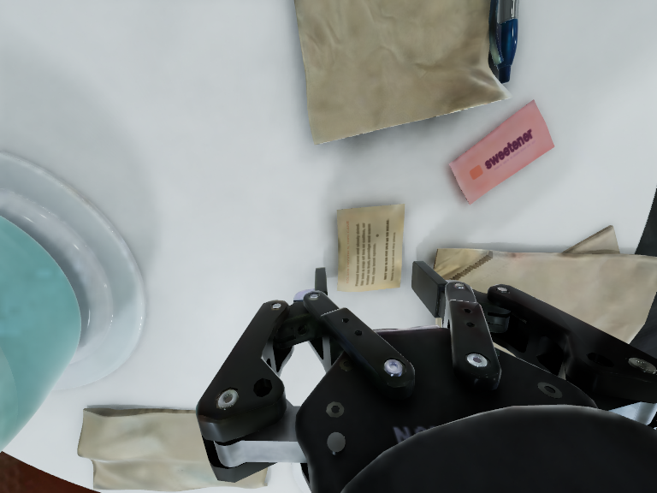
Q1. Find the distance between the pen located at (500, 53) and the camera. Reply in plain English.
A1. I'd estimate 13.0 cm.

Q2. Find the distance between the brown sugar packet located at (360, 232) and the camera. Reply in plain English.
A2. I'd estimate 15.8 cm.

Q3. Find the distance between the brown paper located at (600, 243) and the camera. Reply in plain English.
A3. I'd estimate 17.1 cm.

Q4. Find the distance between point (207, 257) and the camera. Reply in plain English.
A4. I'd estimate 16.8 cm.

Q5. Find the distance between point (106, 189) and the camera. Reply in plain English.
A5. I'd estimate 15.3 cm.

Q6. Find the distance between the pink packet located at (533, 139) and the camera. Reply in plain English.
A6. I'd estimate 14.9 cm.

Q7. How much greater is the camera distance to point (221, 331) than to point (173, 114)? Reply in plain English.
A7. Around 4.6 cm deeper.

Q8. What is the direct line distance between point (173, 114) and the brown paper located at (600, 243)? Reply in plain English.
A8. Best guess: 30.3 cm.

